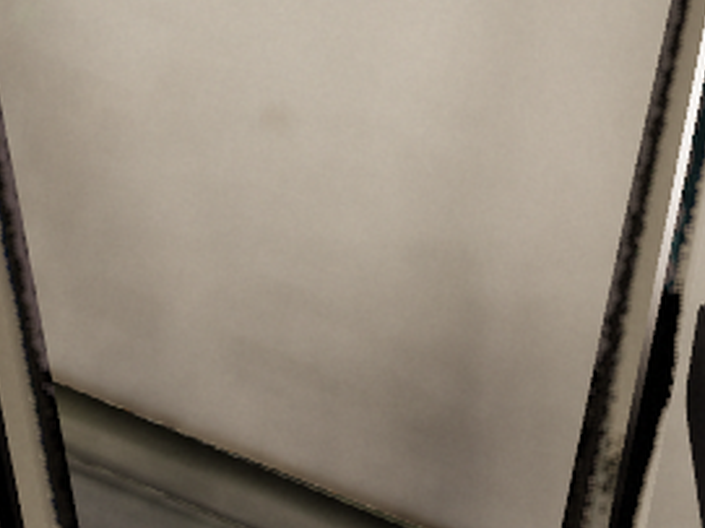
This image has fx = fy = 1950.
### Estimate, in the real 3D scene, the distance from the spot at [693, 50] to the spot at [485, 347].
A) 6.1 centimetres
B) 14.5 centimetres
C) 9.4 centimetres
A

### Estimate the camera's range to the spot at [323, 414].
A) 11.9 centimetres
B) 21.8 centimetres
B

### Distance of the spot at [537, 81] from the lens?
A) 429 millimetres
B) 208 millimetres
B

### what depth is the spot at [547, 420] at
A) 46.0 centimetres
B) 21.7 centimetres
B

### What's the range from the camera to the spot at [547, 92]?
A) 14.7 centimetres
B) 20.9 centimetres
B

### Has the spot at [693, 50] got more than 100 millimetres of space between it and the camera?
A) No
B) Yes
B

